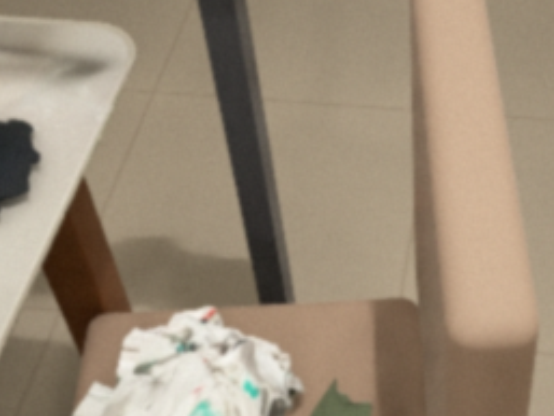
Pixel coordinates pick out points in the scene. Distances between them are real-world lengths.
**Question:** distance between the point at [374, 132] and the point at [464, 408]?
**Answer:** 152 cm

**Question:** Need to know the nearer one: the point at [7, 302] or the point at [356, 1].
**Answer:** the point at [7, 302]

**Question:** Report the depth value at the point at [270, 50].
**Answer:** 239 cm

